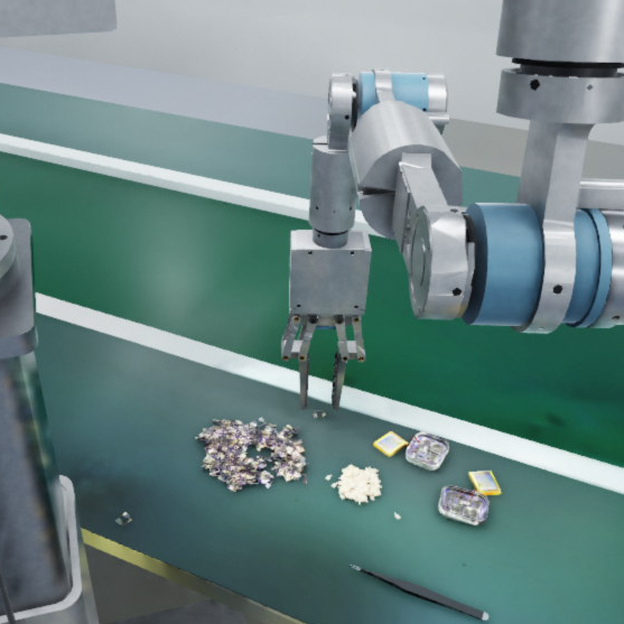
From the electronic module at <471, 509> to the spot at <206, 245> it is 69.5 cm.
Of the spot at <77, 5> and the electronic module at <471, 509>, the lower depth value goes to the spot at <77, 5>.
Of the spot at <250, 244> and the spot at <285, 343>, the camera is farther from the spot at <250, 244>.
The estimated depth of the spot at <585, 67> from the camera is 36.9 cm.
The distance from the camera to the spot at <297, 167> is 155.5 cm.
